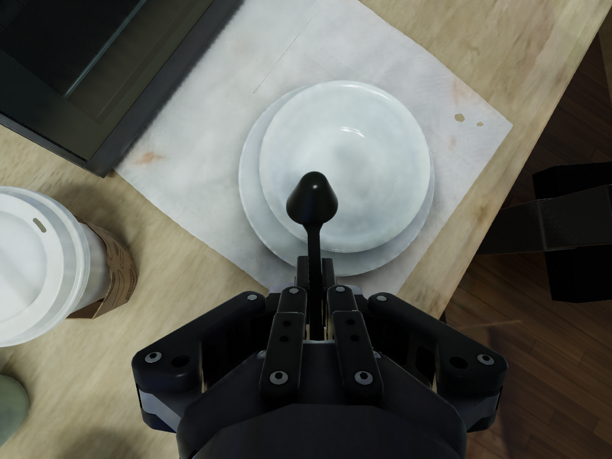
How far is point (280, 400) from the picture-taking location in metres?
0.105

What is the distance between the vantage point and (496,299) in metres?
1.263

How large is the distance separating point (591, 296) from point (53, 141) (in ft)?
4.182

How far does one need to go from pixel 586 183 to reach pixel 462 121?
97.1cm

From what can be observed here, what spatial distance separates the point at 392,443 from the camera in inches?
2.72

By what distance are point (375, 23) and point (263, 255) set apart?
0.251 meters

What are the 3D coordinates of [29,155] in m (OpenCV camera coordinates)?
(-0.244, -0.065, 0.320)

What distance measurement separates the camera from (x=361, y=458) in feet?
0.213

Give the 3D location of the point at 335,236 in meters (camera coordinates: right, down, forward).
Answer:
(0.024, 0.006, 0.300)

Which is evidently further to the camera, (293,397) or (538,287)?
(538,287)

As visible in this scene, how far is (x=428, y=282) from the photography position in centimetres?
33.5

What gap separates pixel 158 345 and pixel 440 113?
328mm

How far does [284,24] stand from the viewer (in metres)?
0.349

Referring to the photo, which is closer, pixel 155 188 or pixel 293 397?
pixel 293 397

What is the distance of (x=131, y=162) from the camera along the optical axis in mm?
323

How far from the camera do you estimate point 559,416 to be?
1.239m

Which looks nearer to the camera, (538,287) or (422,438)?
(422,438)

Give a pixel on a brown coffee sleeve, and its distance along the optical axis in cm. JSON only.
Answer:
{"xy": [128, 282], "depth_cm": 29.2}
